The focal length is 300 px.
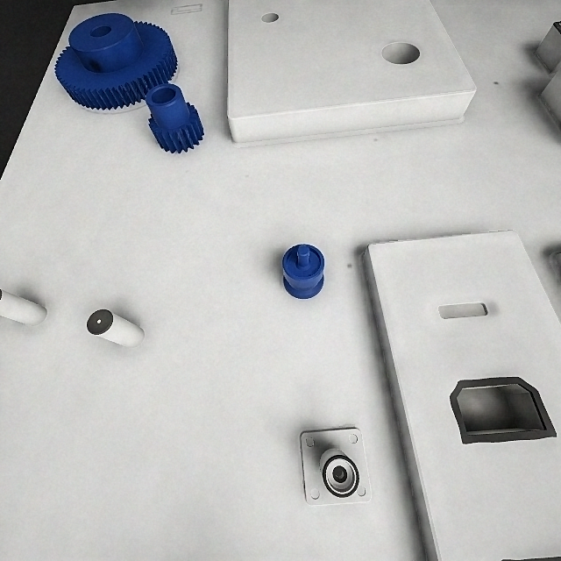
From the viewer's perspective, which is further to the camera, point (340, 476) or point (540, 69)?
point (540, 69)

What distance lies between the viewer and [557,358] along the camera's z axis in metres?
0.083

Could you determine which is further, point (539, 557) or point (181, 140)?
point (181, 140)

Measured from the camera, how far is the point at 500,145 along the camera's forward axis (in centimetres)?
12.8

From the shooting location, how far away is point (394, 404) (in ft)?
0.290

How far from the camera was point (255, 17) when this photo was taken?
158 millimetres

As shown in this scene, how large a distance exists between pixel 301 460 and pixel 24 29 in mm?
322

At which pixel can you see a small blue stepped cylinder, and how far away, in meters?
(298, 263), 0.095 meters

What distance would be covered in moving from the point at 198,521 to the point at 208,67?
20.5cm

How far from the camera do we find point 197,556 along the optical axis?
0.078 m

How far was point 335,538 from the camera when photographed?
0.077 meters

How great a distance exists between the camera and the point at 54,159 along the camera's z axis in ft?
0.471

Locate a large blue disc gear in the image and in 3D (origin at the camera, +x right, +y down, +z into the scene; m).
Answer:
[103, 66], at (-0.090, -0.109, 0.150)

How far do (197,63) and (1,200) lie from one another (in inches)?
4.83

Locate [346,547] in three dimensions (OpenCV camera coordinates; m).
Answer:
(0.017, 0.069, 0.076)

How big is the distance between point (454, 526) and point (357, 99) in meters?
0.146

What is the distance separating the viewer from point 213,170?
13.4cm

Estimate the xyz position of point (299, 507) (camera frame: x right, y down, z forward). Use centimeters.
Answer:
(0.5, 6.2, 8.1)

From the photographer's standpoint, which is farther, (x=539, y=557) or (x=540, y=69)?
(x=540, y=69)
